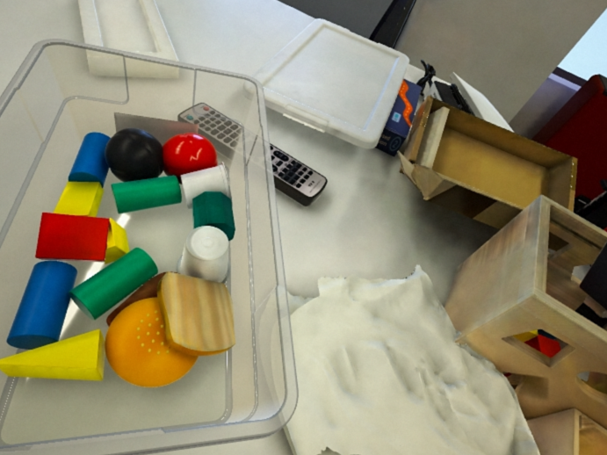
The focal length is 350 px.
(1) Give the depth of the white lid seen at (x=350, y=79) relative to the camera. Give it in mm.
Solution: 572
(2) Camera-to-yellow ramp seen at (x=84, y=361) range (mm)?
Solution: 245
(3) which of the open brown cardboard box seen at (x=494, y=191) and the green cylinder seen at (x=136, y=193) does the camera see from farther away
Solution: open brown cardboard box
